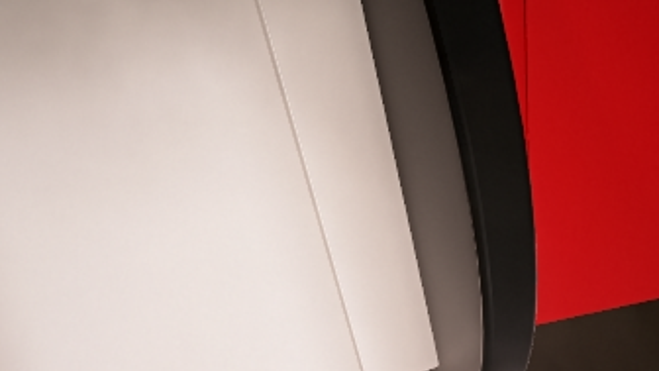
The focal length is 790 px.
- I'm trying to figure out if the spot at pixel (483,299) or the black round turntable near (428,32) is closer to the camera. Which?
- The black round turntable near (428,32).
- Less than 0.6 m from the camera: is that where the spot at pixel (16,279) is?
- Yep.
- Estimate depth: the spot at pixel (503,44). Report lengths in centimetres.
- About 20 cm.
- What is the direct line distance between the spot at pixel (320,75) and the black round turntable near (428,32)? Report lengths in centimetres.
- About 7 cm.
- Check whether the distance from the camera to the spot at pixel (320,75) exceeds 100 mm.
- Yep.
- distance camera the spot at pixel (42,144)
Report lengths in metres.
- About 0.24 m.
